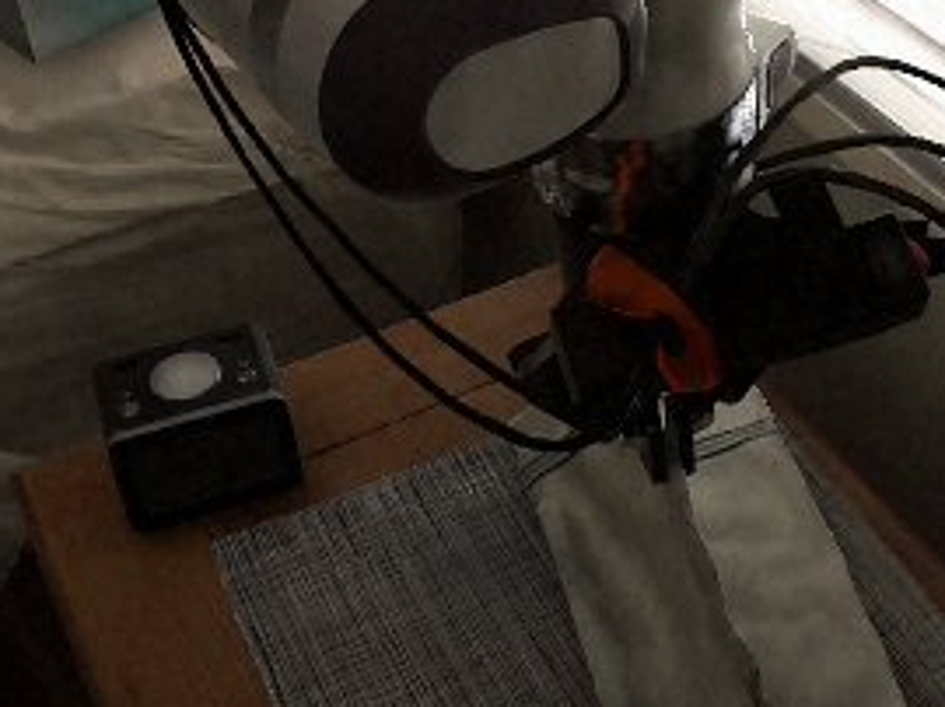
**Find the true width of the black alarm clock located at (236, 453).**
Around 9.9 cm, I'd say.

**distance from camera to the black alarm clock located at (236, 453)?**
Estimated at 83.8 cm.

